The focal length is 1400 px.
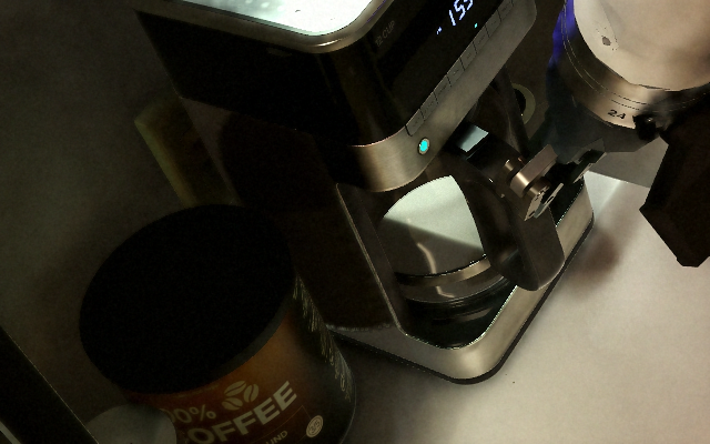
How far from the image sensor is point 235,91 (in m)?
0.930

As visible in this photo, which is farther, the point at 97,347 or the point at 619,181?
the point at 619,181

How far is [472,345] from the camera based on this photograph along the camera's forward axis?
1.047m

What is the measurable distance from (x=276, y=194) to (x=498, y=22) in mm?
203

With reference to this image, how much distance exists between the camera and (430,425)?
1.069 m

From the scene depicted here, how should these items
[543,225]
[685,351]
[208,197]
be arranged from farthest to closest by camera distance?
1. [208,197]
2. [685,351]
3. [543,225]

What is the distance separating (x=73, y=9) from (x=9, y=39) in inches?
2.36

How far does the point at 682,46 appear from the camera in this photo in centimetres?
62.1

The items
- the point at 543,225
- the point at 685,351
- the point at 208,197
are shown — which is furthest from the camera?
the point at 208,197

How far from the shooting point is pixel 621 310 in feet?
3.562

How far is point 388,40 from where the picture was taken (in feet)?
2.799

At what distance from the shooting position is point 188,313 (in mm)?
997

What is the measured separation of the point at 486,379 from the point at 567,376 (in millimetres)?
62

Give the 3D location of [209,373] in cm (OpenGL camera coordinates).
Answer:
(-9.9, -10.3, -95.4)

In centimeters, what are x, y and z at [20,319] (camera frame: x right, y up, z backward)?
(-25.4, -7.4, -106.6)

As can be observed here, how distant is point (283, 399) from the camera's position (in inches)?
39.78

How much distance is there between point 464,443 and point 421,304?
0.113 meters

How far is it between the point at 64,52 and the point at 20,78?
43 mm

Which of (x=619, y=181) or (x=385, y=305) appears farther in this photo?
(x=619, y=181)

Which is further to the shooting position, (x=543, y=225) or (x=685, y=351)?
(x=685, y=351)

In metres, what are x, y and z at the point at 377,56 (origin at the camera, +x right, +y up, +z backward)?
(0.014, 0.101, -0.849)

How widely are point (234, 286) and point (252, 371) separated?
2.53 inches

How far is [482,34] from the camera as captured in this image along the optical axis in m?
0.932
